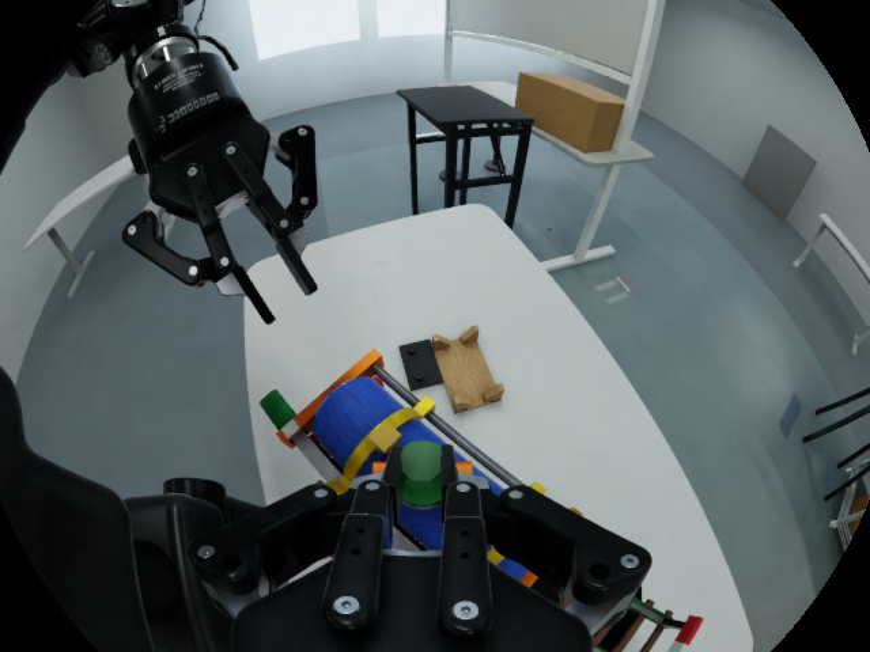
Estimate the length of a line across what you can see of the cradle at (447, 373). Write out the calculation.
Actual span ≈ 12.3 cm
Edge pixels: (409, 384), (486, 362)
Apparent span = √((486 - 409)² + (384 - 362)²) = 80 px
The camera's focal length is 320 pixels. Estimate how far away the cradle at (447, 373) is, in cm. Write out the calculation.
Distance from the camera = focal length × actual span / apparent span = 320 × 12.3 / 80 = 49.2 cm
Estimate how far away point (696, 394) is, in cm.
122.9
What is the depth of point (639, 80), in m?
0.831
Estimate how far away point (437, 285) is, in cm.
59.5
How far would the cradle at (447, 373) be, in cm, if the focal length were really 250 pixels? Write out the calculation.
Distance from the camera = focal length × actual span / apparent span = 250 × 12.3 / 80 = 38.4 cm
